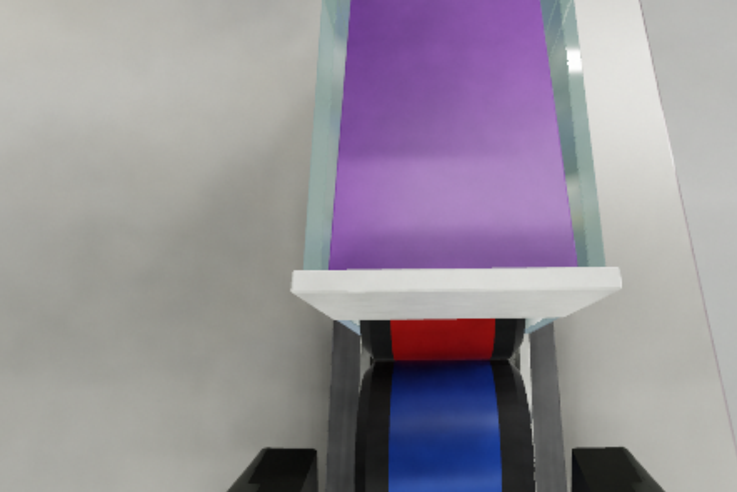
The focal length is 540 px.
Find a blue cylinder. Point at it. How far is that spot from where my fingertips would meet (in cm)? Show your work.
Where the fingertips would meet: pixel (444, 489), depth ≈ 11.4 cm
Blue cylinder: pixel (459, 487), depth ≈ 10.5 cm
Ahead = object depth - fingertip depth = 10.5 - 11.4 = -0.9 cm
Right of the fingertips ≈ 0.3 cm
Down from the fingertips ≈ -0.6 cm
Straight-line distance = √(ahead² + right² + down²) = √((-0.9)² + 0.3² + (-0.6)²) = 1.1 cm
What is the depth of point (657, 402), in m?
0.159
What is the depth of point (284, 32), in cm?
20.0
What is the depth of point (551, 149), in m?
0.095
